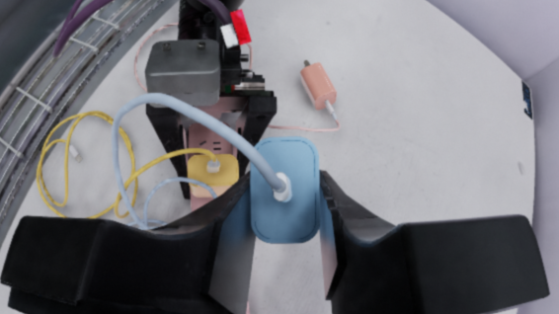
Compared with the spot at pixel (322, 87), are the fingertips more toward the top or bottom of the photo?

bottom

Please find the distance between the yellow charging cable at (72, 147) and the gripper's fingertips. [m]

0.270

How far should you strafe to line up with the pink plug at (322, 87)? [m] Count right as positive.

0.038

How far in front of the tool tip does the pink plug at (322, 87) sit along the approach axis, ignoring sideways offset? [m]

0.184

